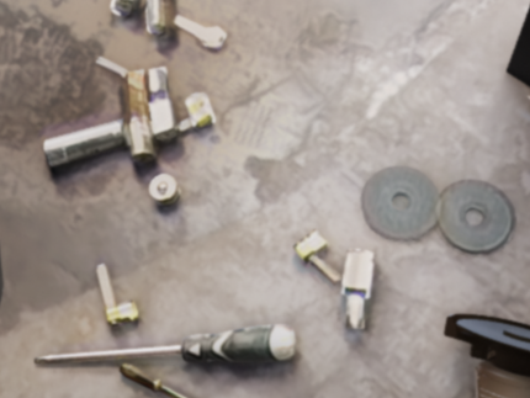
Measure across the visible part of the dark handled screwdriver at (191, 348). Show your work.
Actual size ~ 25.6 cm
Endpoints: (34, 360), (295, 341)
Size in the image = sqrt((295 - 34)**2 + (360 - 341)**2) = 262 px
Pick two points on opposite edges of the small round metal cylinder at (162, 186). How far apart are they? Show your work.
Actual size ~ 3.4 cm
Endpoints: (157, 176), (172, 205)
Size in the image = sqrt((172 - 157)**2 + (205 - 176)**2) = 33 px
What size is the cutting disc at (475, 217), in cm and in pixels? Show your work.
Actual size ~ 7.3 cm
Endpoints: (440, 212), (516, 224)
Size in the image = sqrt((516 - 440)**2 + (224 - 212)**2) = 77 px
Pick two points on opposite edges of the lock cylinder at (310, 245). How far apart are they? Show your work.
Actual size ~ 3.2 cm
Endpoints: (298, 256), (323, 235)
Size in the image = sqrt((323 - 298)**2 + (256 - 235)**2) = 33 px
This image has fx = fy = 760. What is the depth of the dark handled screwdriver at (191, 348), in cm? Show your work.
Depth = focal length * actual size / size in the image = 760 * 25.6 / 262 = 74.3 cm
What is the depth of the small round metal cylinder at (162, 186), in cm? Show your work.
Depth = focal length * actual size / size in the image = 760 * 3.4 / 33 = 78.3 cm
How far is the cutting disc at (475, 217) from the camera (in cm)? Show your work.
Depth = focal length * actual size / size in the image = 760 * 7.3 / 77 = 72.1 cm
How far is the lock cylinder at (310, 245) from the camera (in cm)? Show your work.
Depth = focal length * actual size / size in the image = 760 * 3.2 / 33 = 73.7 cm
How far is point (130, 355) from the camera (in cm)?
72.4
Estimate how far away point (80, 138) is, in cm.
82.5
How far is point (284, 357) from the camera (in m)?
0.69
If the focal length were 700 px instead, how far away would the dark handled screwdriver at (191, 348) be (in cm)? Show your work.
Depth = focal length * actual size / size in the image = 700 * 25.6 / 262 = 68.4 cm
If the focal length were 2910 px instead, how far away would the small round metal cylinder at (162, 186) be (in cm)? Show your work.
Depth = focal length * actual size / size in the image = 2910 * 3.4 / 33 = 299.8 cm
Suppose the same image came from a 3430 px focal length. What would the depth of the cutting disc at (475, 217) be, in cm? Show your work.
Depth = focal length * actual size / size in the image = 3430 * 7.3 / 77 = 325.2 cm
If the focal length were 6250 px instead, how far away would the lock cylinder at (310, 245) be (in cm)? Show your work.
Depth = focal length * actual size / size in the image = 6250 * 3.2 / 33 = 606.1 cm
